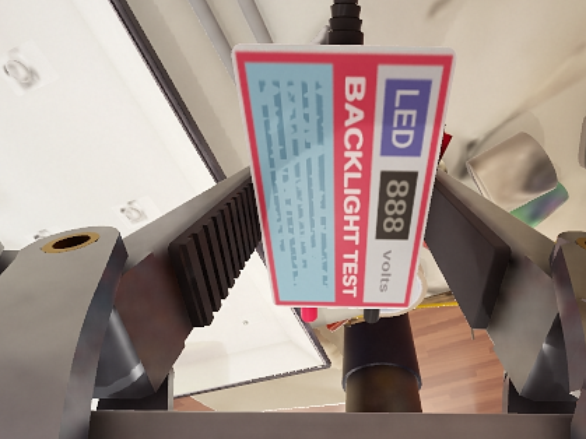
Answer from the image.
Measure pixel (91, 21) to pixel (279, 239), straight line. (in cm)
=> I'd say 23.3 cm.
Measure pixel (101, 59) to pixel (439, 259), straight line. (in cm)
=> I'd say 28.0 cm.
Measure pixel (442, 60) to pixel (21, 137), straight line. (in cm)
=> I'd say 34.8 cm.
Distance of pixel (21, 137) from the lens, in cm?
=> Roughly 29.1 cm.
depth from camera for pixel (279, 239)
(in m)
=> Somewhere near 0.097 m.
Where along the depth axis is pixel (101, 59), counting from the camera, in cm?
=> Maybe 24.3 cm.
